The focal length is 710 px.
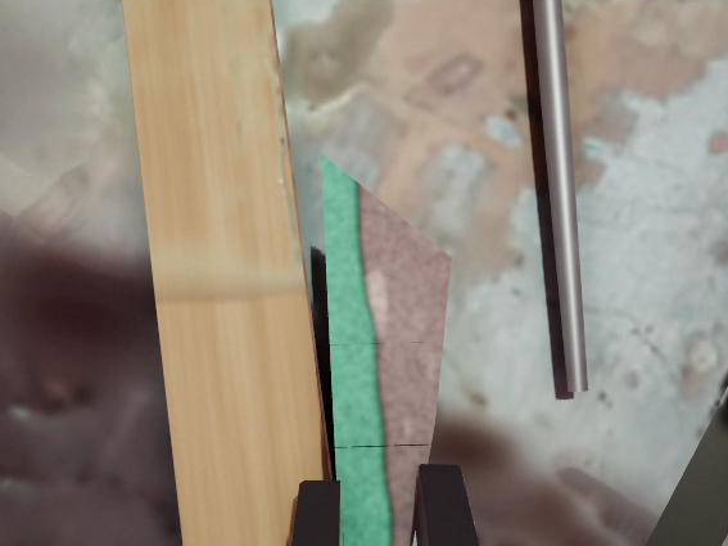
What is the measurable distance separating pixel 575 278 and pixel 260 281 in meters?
0.076

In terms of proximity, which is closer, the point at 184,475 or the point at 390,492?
the point at 390,492

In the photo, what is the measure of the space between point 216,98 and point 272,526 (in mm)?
104

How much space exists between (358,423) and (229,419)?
52 mm

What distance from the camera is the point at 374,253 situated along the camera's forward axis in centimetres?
13.4

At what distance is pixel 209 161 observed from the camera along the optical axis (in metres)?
0.175

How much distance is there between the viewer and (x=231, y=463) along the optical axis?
170mm

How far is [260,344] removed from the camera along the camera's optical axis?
0.171 meters

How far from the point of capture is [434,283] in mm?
134

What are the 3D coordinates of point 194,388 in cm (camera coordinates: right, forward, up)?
(-4.1, 17.1, -2.8)

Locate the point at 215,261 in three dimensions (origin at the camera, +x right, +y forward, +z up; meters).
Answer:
(-0.036, 0.173, 0.003)

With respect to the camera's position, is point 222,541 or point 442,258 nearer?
point 442,258

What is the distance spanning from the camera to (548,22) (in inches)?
6.93

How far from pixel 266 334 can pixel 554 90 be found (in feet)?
0.300

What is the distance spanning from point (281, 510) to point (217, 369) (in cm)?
3.7

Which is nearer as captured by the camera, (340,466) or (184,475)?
(340,466)

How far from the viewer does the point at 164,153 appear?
0.175 m

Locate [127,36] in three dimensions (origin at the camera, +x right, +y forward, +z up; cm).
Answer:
(-5.9, 17.7, 5.9)

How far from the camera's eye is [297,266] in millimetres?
172

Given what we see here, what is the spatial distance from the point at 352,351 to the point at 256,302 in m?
0.048

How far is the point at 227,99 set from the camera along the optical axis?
175 mm
